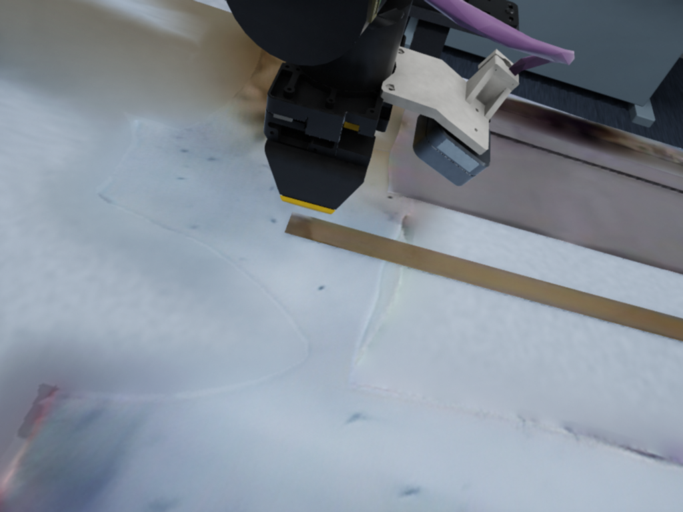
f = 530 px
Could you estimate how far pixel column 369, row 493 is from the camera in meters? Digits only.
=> 0.29
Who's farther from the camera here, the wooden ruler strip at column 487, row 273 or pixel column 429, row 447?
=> wooden ruler strip at column 487, row 273
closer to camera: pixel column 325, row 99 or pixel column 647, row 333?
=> pixel column 325, row 99
